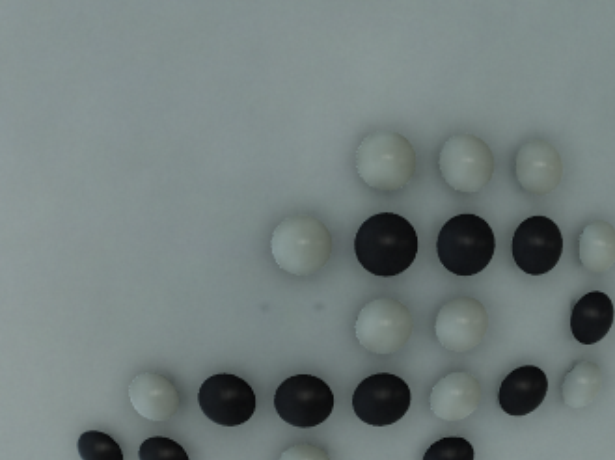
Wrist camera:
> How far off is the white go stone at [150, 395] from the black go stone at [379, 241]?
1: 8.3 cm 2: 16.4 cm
1
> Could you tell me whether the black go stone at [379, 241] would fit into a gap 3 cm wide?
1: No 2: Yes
2
